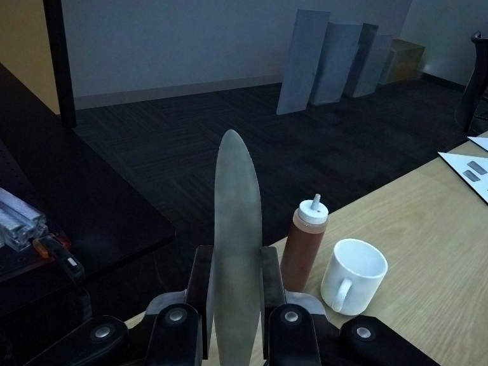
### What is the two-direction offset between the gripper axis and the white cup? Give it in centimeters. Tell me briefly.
Just 16.4 cm right and 20.3 cm down.

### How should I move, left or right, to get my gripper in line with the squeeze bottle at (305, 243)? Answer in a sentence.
The answer is right.

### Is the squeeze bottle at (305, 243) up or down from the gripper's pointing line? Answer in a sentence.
It's down in the gripper's frame.

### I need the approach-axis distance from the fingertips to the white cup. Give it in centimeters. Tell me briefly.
27.9 cm from the fingertips.

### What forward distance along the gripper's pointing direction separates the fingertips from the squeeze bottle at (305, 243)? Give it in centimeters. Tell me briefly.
30.3 cm or so.

